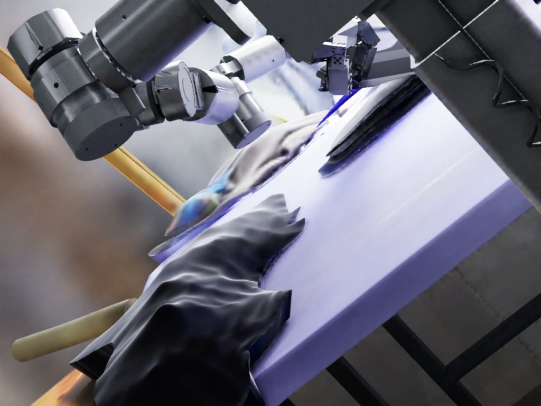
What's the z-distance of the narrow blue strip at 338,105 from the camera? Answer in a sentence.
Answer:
The distance from the camera to the narrow blue strip at 338,105 is 357 cm.
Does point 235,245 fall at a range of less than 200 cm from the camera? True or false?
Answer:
False.
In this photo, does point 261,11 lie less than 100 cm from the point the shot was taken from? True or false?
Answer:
False.
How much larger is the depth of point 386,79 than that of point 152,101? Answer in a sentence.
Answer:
The distance from the camera to point 386,79 minus the distance to point 152,101 comes out to 47 cm.
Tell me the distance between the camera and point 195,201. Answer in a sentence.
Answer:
The picture puts point 195,201 at a depth of 370 cm.
